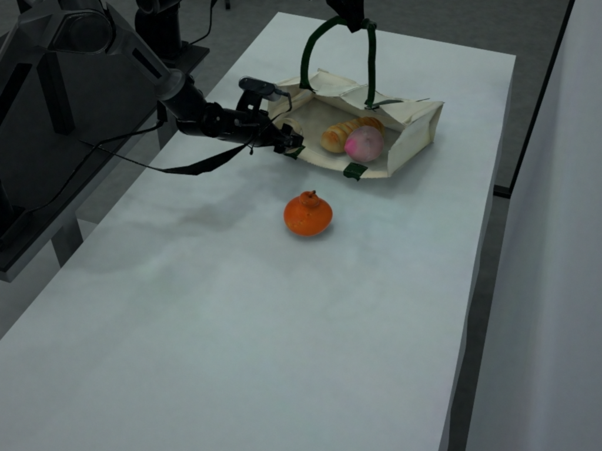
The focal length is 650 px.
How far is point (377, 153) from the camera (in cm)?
127.1
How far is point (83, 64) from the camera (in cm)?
146.3
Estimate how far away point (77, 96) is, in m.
1.37
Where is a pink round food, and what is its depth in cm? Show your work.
Pixel: (366, 144)
Edges: (348, 155), (380, 133)
Span in pixels = sqrt((380 - 348)^2 + (155 - 133)^2) = 39 px
Physical span ≈ 7.5 cm
Distance = focal length * physical span / span in pixels = 650 * 7.5 / 39 = 125.0 cm
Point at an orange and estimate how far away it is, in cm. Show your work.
Pixel: (305, 218)
Edges: (291, 230), (323, 199)
Span in pixels = sqrt((323 - 291)^2 + (230 - 199)^2) = 45 px
Physical span ≈ 8.2 cm
Distance = focal length * physical span / span in pixels = 650 * 8.2 / 45 = 118.4 cm
